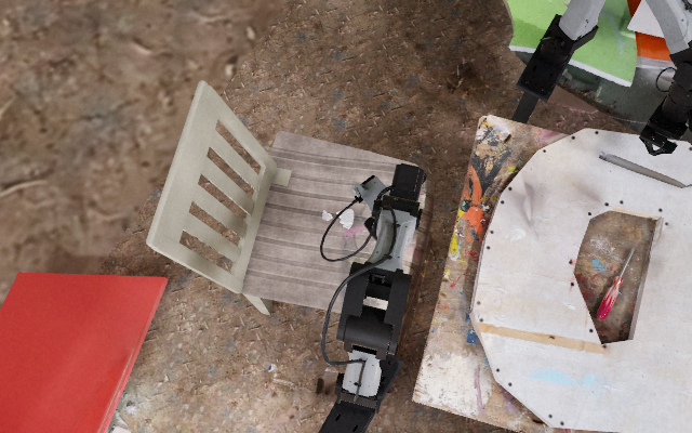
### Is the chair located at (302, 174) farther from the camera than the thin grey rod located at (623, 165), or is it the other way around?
the chair

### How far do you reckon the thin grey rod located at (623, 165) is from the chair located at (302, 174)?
0.74 m

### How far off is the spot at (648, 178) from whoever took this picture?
1.37 m

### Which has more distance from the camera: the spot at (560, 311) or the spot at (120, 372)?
the spot at (120, 372)

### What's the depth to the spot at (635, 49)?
1.56 m

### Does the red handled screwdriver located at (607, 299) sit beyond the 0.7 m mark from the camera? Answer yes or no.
yes

